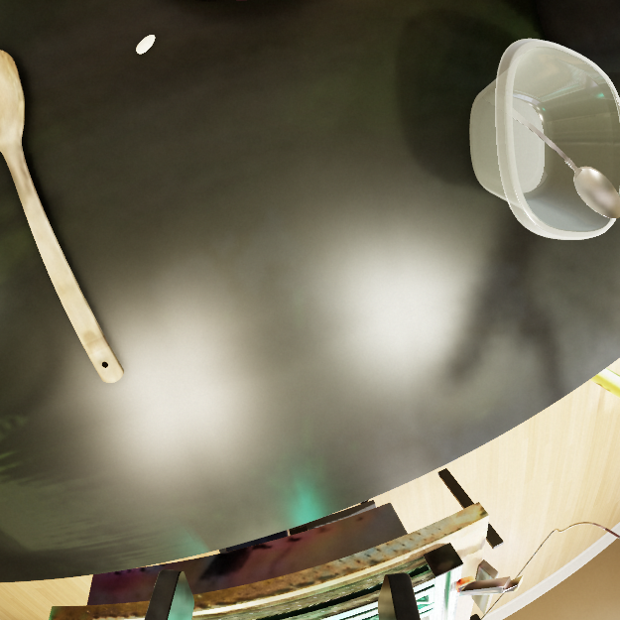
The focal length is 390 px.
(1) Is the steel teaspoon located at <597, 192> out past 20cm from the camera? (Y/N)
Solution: Y
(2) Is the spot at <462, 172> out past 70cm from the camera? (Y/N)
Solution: N
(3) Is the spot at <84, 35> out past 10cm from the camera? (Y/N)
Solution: Y
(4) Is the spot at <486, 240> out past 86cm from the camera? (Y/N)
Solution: N
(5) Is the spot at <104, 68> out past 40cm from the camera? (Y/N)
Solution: N
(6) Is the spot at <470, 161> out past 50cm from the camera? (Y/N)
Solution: N
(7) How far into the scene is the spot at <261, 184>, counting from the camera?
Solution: 28.6cm
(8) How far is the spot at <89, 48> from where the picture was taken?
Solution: 22.1cm
